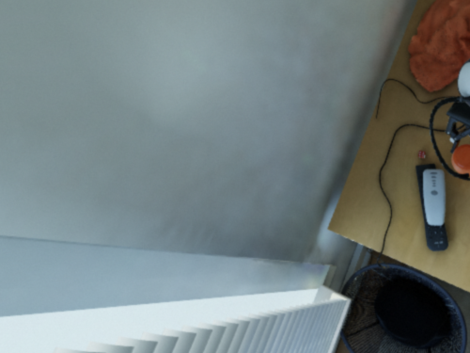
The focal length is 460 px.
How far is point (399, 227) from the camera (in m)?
1.182
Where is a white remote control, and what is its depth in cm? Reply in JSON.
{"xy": [431, 178], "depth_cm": 113.8}
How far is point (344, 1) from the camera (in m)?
0.988
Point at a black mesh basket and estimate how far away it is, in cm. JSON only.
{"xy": [421, 320], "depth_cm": 159.1}
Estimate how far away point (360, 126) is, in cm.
137.5
